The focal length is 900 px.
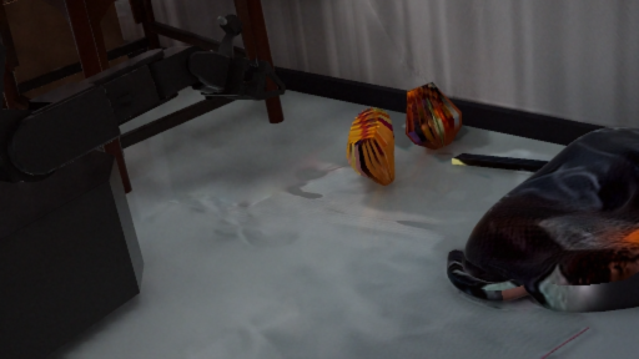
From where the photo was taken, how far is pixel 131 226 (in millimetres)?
1466

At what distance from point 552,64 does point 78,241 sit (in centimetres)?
95.5

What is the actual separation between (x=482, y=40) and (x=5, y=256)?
1.028m

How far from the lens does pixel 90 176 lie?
1.367 metres

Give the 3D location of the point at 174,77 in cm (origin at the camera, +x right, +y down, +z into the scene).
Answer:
(-23.0, -16.1, 141.7)

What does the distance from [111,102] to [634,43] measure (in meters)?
0.922

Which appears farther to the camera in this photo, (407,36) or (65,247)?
(407,36)

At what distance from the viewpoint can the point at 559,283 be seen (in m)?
1.316

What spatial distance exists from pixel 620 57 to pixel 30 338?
111.9 cm

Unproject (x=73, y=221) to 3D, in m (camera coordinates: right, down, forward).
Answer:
(-0.361, 0.061, 1.314)

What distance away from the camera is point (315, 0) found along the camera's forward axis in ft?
6.737

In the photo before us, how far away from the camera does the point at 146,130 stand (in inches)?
72.25

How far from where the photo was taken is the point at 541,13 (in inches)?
66.84

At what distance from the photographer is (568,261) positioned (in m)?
1.323

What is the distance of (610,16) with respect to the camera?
1.611 meters

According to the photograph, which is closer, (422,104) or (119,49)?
(422,104)

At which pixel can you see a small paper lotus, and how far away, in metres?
[439, 131], 1.774 metres

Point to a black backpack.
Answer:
[593, 238]

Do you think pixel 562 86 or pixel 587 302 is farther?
pixel 562 86

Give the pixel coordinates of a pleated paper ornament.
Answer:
[377, 130]
